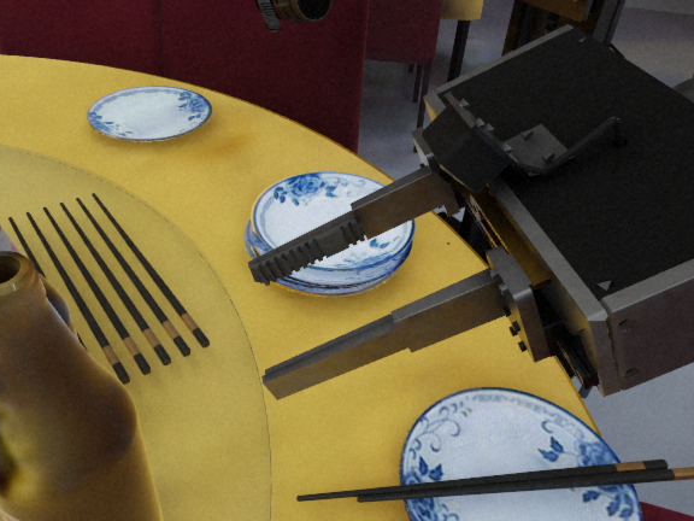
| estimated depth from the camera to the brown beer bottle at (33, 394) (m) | 0.24 |
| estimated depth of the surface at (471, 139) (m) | 0.21 |
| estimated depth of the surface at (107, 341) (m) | 0.48 |
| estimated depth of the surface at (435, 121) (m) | 0.22 |
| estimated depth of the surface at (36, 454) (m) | 0.26 |
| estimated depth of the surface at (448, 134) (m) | 0.21 |
